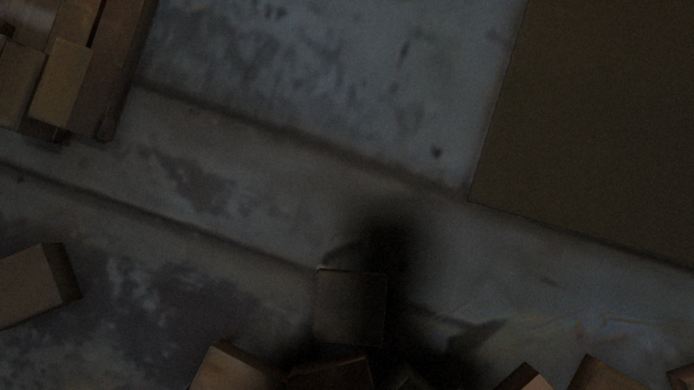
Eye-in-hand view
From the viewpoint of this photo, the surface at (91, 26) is 9.1 inches away.
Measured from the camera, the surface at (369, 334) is 8.5 inches away.
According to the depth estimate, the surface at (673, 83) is 9.0 inches from the camera.
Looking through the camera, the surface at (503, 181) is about 9.0 inches away.
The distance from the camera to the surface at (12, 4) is 9.2 inches.
